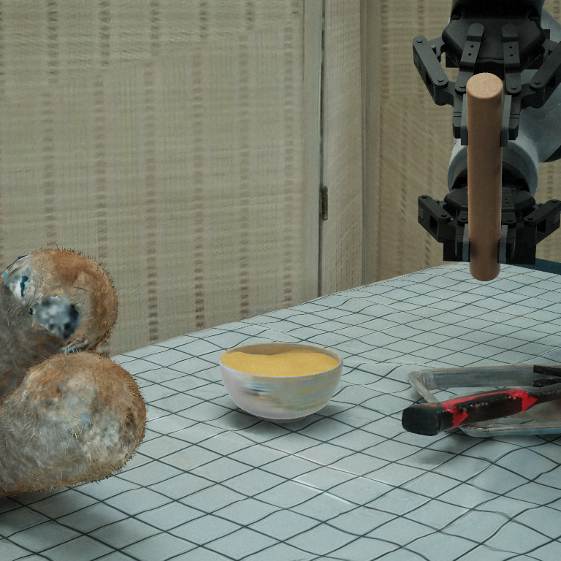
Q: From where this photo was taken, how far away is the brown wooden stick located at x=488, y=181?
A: 1.05 m.
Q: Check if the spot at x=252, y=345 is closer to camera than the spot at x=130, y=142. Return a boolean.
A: True
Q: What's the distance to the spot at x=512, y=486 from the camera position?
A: 1.07 m.
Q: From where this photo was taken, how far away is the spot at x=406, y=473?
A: 1.10 m.
